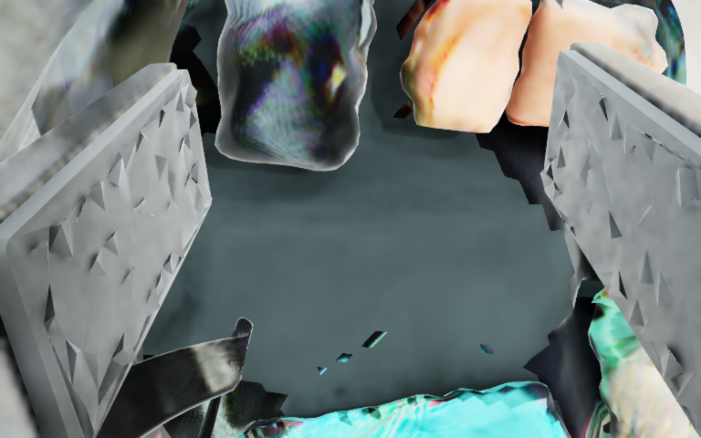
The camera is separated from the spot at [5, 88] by 10.3 cm.
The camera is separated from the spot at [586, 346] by 37.9 cm.
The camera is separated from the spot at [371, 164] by 33.5 cm.
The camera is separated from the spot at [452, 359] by 35.1 cm.
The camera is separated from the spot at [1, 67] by 10.0 cm.
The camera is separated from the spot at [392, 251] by 31.9 cm.
